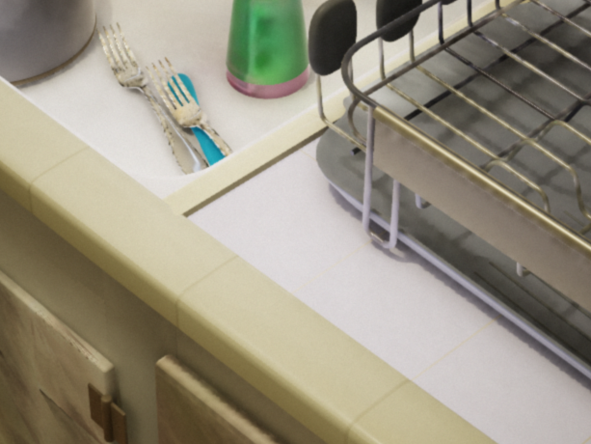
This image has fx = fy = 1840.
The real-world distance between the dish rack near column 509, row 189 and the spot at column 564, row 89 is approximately 0.21m.
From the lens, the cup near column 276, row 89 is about 1.65m away.
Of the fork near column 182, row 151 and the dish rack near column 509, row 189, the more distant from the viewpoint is the fork.
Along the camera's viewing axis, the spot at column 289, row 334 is 1.19m out.
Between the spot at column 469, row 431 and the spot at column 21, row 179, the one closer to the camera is the spot at column 469, row 431.
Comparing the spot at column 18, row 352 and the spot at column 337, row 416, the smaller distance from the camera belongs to the spot at column 337, row 416.
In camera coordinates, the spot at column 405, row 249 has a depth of 1.26m.
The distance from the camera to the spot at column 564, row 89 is 1.30m.
